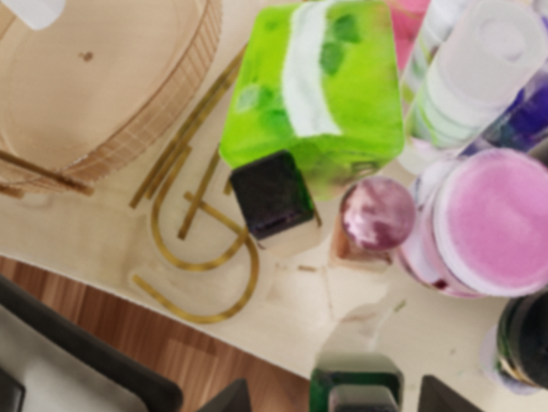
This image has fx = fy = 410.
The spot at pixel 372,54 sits 19.1 cm from the camera.
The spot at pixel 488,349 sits 22.4 cm from the camera.
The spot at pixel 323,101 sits 18.7 cm from the camera.
